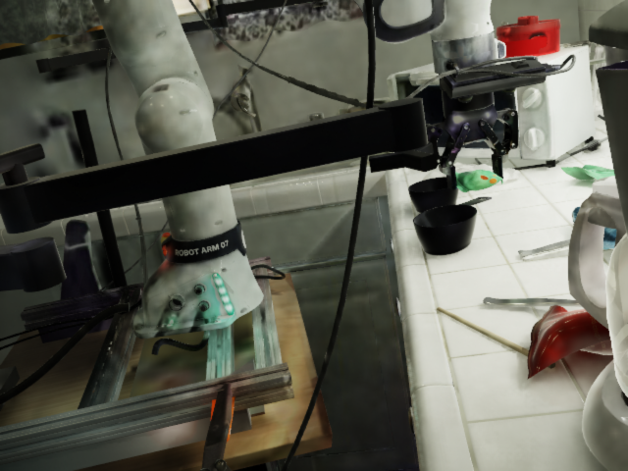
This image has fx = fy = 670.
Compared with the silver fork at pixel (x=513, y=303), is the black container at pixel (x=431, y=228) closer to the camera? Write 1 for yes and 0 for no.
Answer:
0
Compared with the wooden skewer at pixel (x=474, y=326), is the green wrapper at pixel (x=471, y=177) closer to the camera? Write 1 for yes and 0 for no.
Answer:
0
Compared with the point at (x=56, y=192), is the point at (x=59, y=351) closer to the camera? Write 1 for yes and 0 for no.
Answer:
0
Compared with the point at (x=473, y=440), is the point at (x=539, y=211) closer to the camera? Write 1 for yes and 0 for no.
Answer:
0
